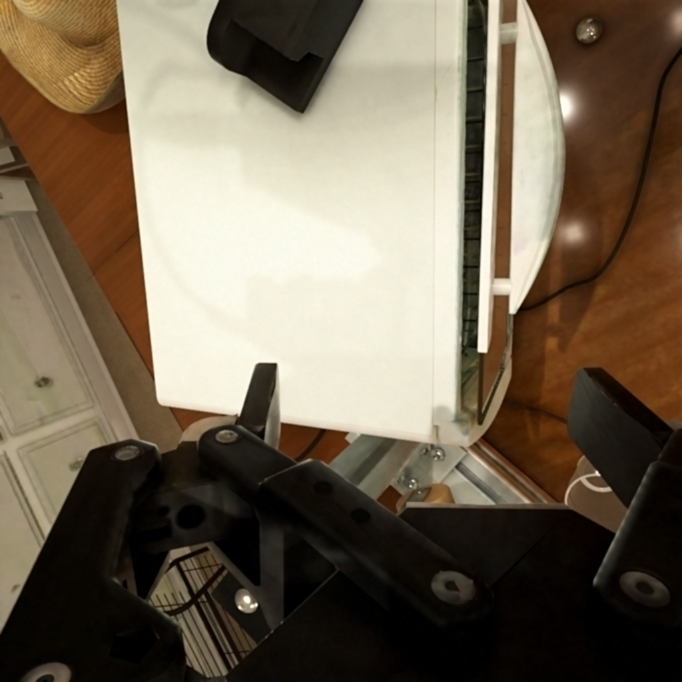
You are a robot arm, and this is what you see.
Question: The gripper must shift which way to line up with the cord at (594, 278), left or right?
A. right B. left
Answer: A

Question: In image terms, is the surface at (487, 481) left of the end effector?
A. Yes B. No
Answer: B

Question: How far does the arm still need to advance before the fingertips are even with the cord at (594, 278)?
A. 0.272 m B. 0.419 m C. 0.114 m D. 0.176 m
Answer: A

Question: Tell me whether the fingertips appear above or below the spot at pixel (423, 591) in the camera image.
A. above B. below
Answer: A

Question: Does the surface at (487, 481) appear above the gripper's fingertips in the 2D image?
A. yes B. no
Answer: B

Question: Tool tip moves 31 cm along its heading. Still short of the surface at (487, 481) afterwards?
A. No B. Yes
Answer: A

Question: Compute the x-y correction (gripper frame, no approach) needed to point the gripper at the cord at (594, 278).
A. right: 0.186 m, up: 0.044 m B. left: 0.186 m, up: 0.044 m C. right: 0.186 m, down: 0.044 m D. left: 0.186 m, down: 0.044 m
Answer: C

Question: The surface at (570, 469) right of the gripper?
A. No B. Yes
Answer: B

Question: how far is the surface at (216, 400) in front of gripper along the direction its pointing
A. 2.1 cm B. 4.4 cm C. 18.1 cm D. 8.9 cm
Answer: C

